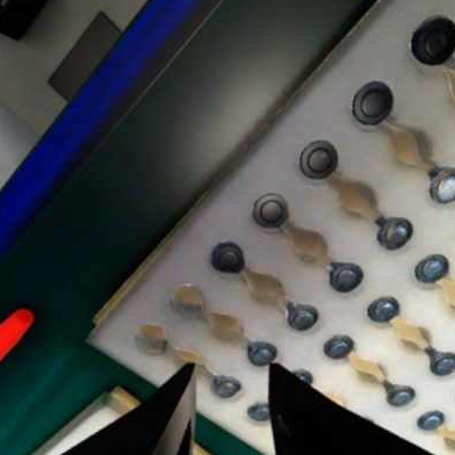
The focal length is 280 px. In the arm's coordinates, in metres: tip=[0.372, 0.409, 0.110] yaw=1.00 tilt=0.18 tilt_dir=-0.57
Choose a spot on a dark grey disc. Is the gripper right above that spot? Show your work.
Dark grey disc: at (276, 215)
Going straight down, the gripper lands at: (229, 323)
Gap right in the picture ≈ 0.016 m
Gap up in the picture ≈ 0.048 m
Picture right, in the arm's axes = (cos(yaw), sin(yaw)) = (cos(1.00), sin(1.00)) = (0.540, 0.841)
Picture up, in the arm's axes = (-sin(yaw), cos(yaw)) = (-0.841, 0.540)
Move = gap right × picture right + gap up × picture up = 0.016 × (0.540, 0.841) + 0.048 × (-0.841, 0.540) = (-0.032, 0.039) m
Target = tip + move = (0.372, 0.409) + (-0.032, 0.039) = (0.340, 0.448) m
Length of the move = √((-0.032)² + 0.039²) = 0.050 m
Lined up (within 0.02 m)? 0.050 ≥ 0.02, so no
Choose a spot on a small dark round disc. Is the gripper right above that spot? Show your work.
Small dark round disc: at (225, 257)
Going straight down, the gripper lands at: (229, 323)
Gap right in the picture ≈ -0.002 m
Gap up in the picture ≈ 0.032 m
Picture right, in the arm's axes = (cos(yaw), sin(yaw)) = (cos(1.00), sin(1.00)) = (0.540, 0.841)
Picture up, in the arm's axes = (-sin(yaw), cos(yaw)) = (-0.841, 0.540)
Move = gap right × picture right + gap up × picture up = -0.002 × (0.540, 0.841) + 0.032 × (-0.841, 0.540) = (-0.028, 0.016) m
Target = tip + move = (0.372, 0.409) + (-0.028, 0.016) = (0.344, 0.425) m
Length of the move = √((-0.028)² + 0.016²) = 0.032 m
Lined up (within 0.02 m)? 0.032 ≥ 0.02, so no
